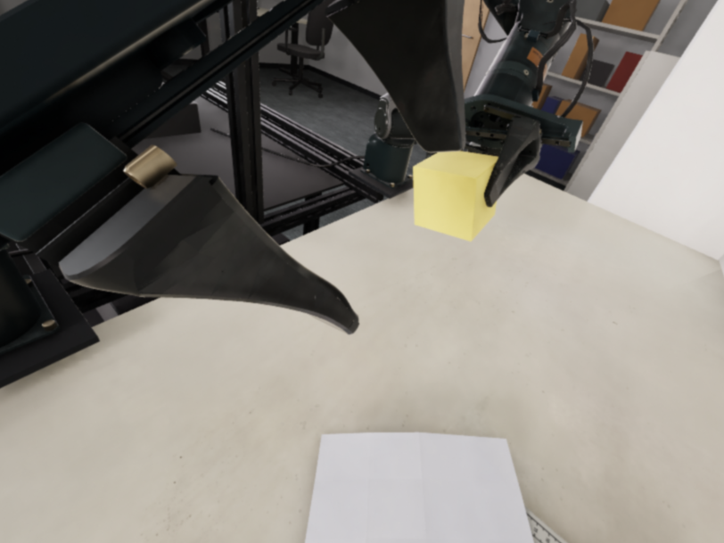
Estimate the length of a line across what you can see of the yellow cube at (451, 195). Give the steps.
Real size ~ 6.3 cm
Edges: (413, 194), (483, 197)
Size in the image = sqrt((483 - 413)**2 + (197 - 194)**2) = 70 px
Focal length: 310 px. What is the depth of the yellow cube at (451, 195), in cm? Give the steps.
Depth = focal length * real size / size in the image = 310 * 6.3 / 70 = 27.9 cm
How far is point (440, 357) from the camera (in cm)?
39.8
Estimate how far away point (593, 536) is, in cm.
28.3
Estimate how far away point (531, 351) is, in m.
0.44
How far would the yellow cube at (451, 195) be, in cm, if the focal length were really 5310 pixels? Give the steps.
Depth = focal length * real size / size in the image = 5310 * 6.3 / 70 = 477.9 cm
